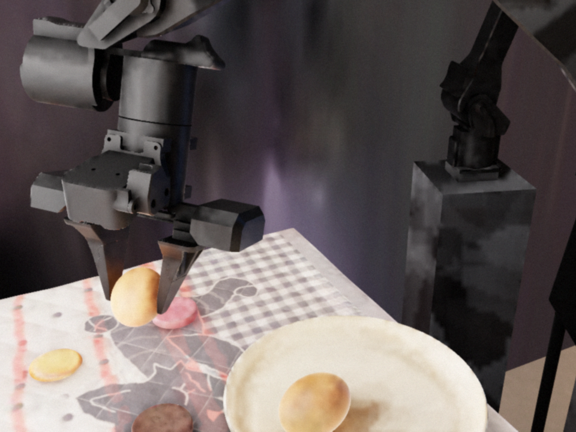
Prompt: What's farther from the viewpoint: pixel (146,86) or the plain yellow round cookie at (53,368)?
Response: The plain yellow round cookie at (53,368).

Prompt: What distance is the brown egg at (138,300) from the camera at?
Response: 18.9 inches.

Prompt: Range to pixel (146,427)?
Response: 17.6 inches.

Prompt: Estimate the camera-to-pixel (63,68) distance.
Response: 17.8 inches.

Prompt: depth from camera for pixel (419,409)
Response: 18.4 inches.

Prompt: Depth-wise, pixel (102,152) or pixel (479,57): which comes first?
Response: Pixel (102,152).

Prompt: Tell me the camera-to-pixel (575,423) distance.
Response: 21.9 inches.

